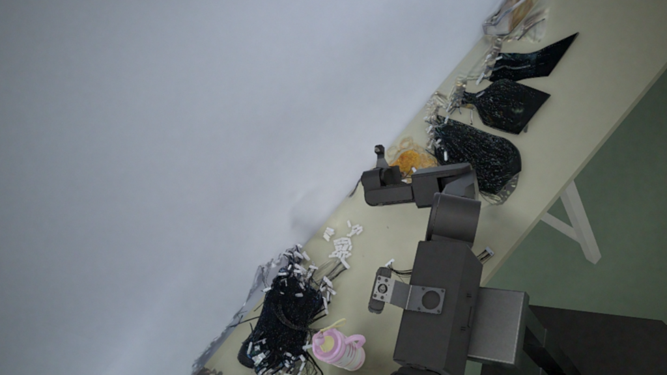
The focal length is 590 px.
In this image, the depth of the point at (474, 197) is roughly one hundred forty-two centimetres.
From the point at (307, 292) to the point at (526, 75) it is one hundred one centimetres.
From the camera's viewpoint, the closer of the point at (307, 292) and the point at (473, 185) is the point at (473, 185).
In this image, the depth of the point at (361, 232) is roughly one hundred ninety-six centimetres.
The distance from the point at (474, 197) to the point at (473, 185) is six centimetres.
